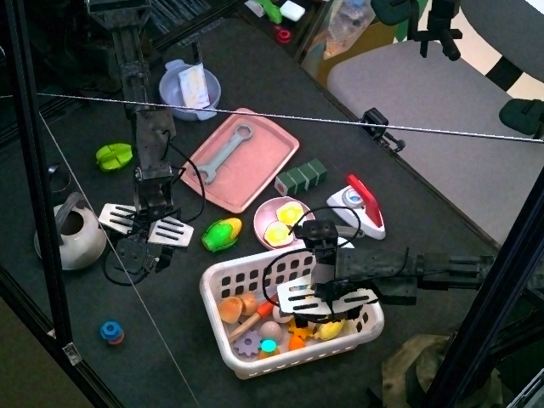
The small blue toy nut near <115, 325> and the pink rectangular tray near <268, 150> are 0.48 m apart.
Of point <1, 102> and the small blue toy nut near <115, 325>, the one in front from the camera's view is the small blue toy nut near <115, 325>.
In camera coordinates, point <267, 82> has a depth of 2.03 m.
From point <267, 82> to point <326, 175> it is 0.25 m.
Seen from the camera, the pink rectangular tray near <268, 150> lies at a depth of 1.94 m.
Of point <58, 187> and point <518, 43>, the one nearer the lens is point <58, 187>.
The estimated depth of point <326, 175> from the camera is 1.92 m.
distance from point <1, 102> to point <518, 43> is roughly 1.23 m
